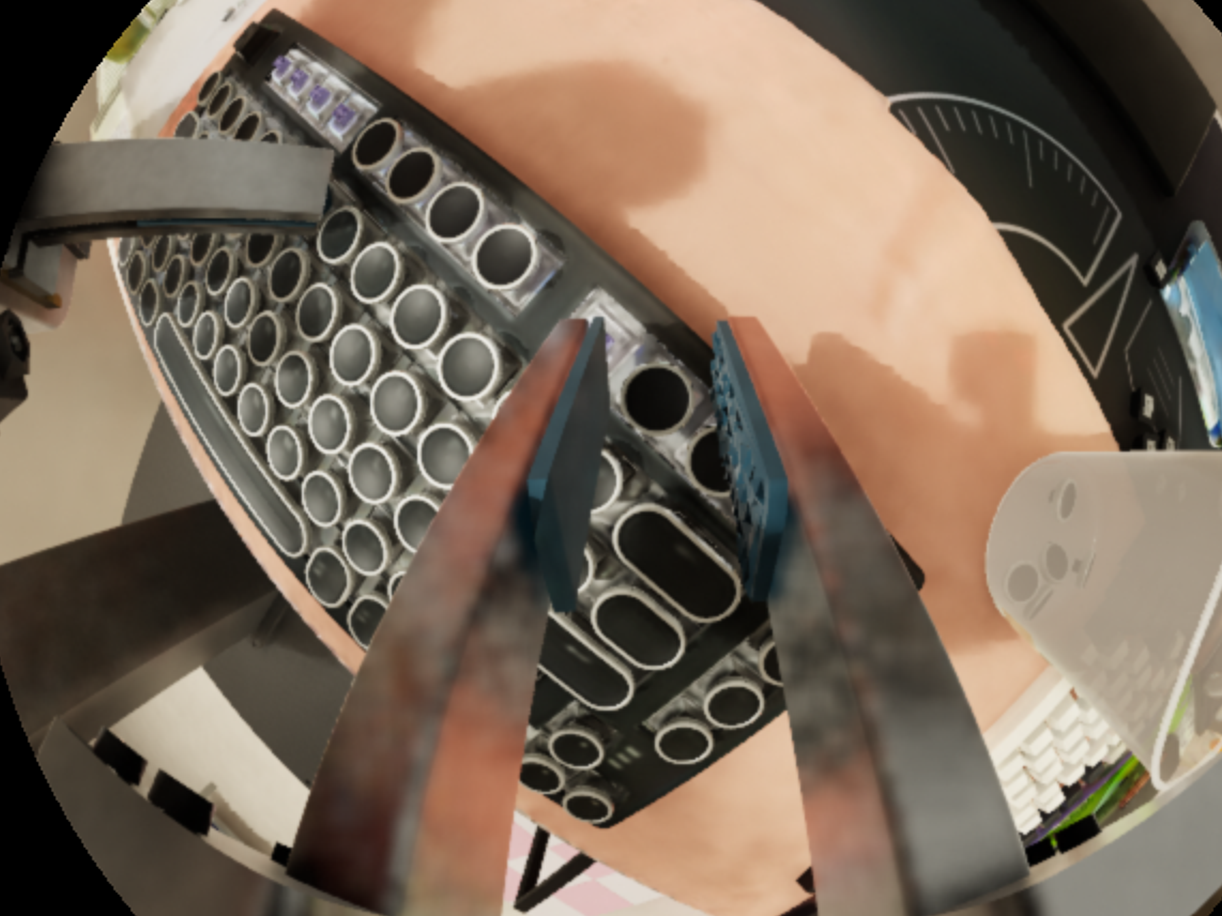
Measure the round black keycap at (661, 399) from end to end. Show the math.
Actual span ~ 1.6 cm
Edge pixels: (620, 399), (695, 399)
Span in pixels = 695 - 620 = 75 px
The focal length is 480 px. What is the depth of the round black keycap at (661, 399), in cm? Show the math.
Distance from the camera = focal length * actual span / span in pixels = 480 * 1.6 / 75 = 10.2 cm
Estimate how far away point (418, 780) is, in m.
0.021
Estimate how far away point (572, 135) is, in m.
0.126
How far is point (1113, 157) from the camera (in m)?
0.125
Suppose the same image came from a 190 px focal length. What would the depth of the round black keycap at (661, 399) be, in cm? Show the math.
Distance from the camera = focal length * actual span / span in pixels = 190 * 1.6 / 75 = 4.1 cm
